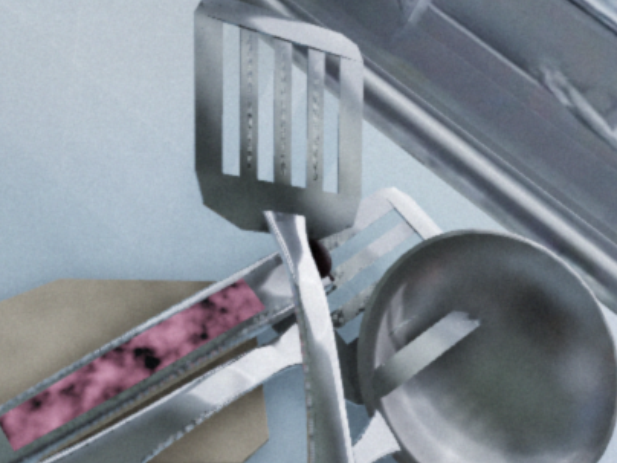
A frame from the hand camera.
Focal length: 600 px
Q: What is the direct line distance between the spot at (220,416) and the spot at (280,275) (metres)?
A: 0.06
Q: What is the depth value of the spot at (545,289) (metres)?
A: 0.25
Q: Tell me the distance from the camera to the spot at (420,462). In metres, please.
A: 0.23
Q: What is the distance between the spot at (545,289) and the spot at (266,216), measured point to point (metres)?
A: 0.13
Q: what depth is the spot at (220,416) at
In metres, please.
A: 0.21
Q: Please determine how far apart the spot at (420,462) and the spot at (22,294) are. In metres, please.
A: 0.16
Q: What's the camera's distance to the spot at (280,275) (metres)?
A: 0.24
